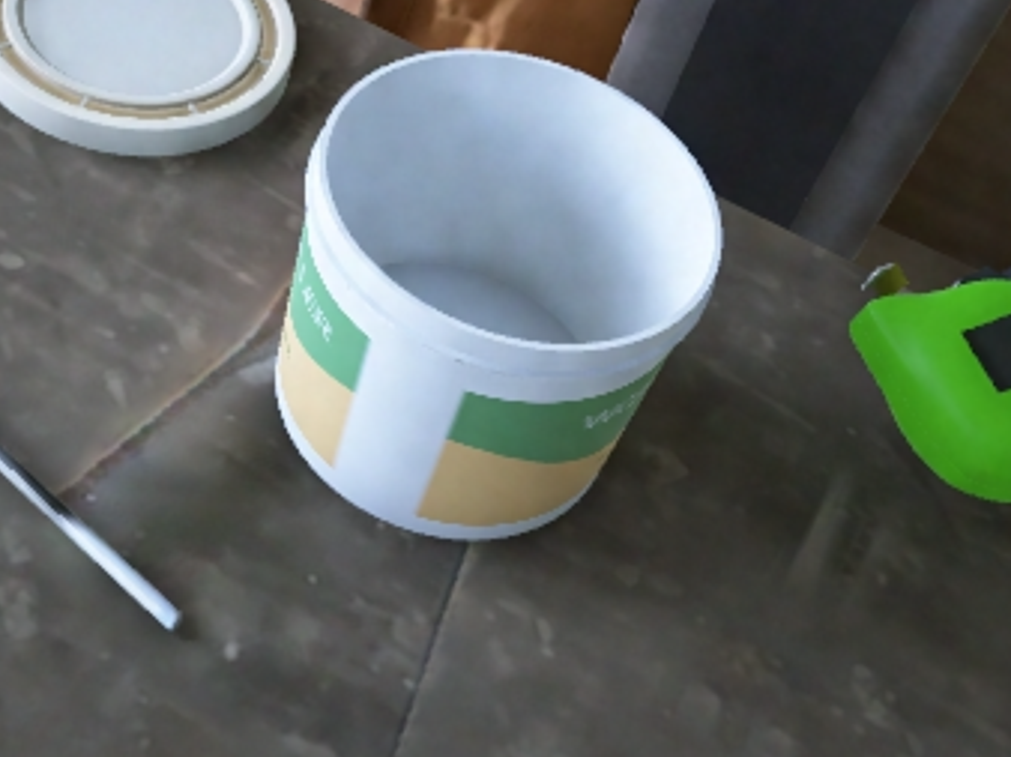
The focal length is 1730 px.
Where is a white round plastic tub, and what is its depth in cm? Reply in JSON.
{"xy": [441, 333], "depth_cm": 42.1}
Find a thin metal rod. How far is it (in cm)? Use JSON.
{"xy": [160, 611], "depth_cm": 44.8}
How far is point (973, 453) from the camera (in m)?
0.480
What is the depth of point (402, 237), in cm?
53.7
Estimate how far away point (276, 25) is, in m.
0.604
